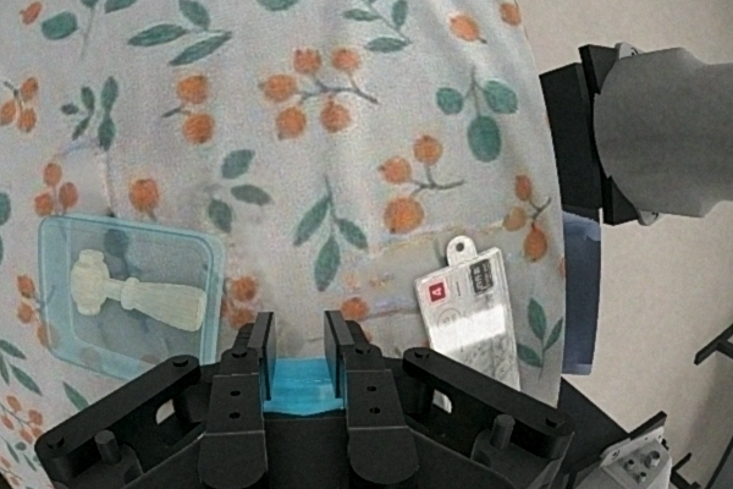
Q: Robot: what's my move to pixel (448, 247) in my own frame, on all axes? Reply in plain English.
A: That's 11.3 centimeters right, 1.7 centimeters up and 10.8 centimeters forward.
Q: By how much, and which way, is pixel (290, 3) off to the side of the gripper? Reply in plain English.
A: Just about 0.5 centimeters left.
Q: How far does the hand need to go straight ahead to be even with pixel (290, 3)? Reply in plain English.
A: Pixel (290, 3) is 11.3 centimeters ahead.
